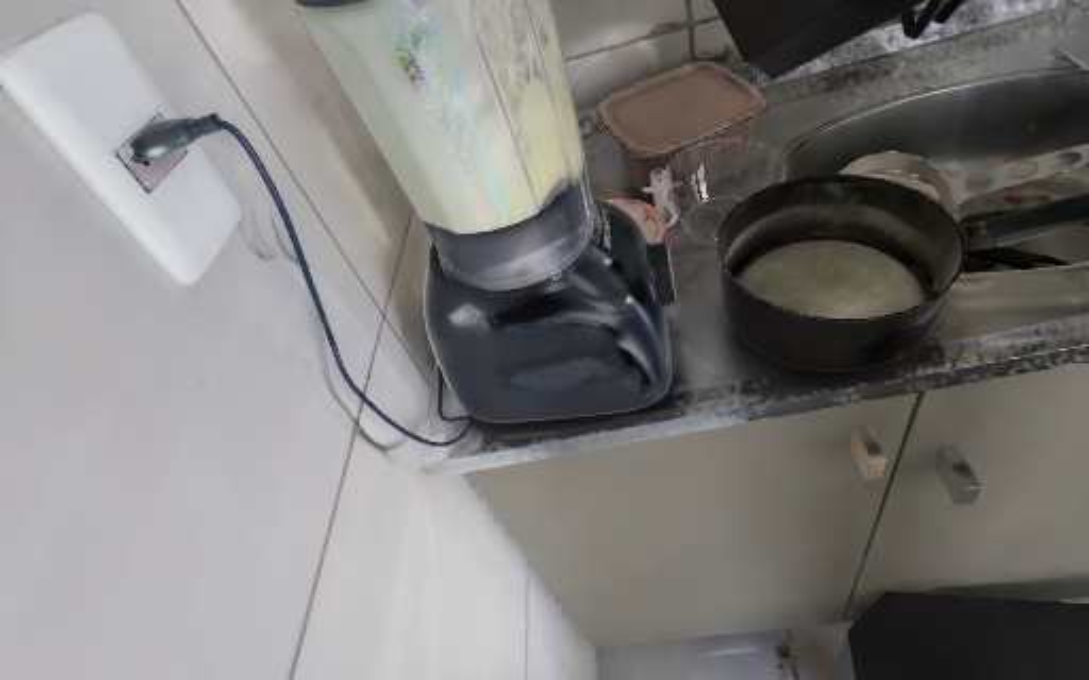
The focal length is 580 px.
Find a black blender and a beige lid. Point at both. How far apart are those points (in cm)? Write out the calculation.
Black blender: pixel (581, 336), depth ~ 44.4 cm
Beige lid: pixel (698, 90), depth ~ 70.7 cm
Difference in the image plane ~ 33.9 cm
Depth difference = 70.7 - 44.4 = 26.3 cm
Total distance = sqrt(difference in the image plane**2 + depth difference**2) = sqrt(33.9**2 + 26.3**2) = 42.9 cm
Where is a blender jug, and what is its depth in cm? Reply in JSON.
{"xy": [464, 92], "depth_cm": 31.2}
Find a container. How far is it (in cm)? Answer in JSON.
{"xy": [632, 160], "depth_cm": 68.9}
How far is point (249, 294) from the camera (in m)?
0.353
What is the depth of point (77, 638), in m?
0.221
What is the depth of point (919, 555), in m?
0.791
